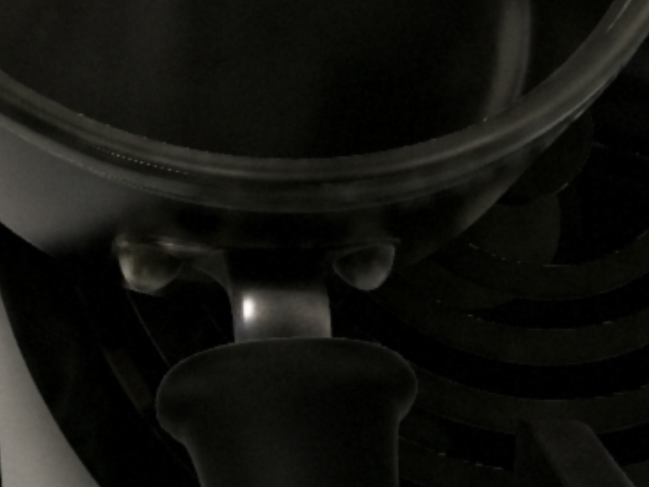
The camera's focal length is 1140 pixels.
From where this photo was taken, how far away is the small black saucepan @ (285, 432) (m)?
~0.148m
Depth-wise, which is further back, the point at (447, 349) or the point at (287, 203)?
the point at (447, 349)
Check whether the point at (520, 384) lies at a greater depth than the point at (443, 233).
yes
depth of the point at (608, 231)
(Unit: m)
~0.309m
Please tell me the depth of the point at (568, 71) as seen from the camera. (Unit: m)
~0.175m
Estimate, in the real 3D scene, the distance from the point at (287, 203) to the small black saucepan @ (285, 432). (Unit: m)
~0.034m
